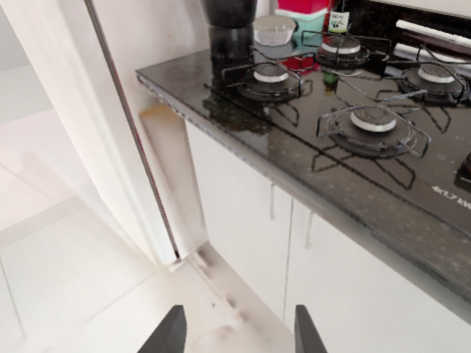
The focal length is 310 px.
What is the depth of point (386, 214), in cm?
37.9
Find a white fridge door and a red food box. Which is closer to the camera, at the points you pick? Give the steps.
White fridge door: pixel (60, 47), depth ≈ 68.0 cm
Red food box: pixel (292, 4), depth ≈ 86.7 cm
Compare the depths: 68.0 < 86.7
Closer to the camera: white fridge door
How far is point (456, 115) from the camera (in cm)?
55.3
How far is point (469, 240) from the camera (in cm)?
35.0
